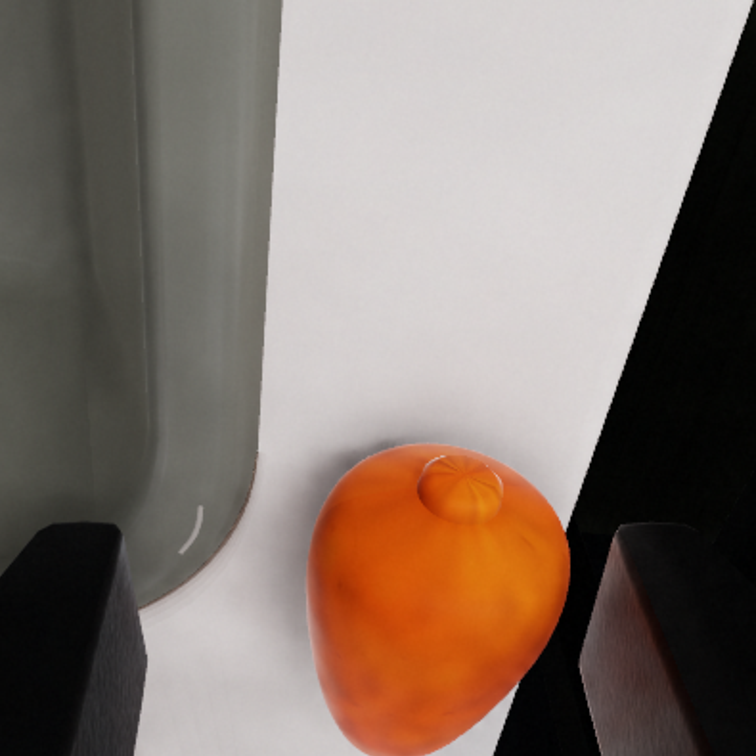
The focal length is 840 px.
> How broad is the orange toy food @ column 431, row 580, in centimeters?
3.0 cm.
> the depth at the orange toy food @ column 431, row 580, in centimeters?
8.9 cm.
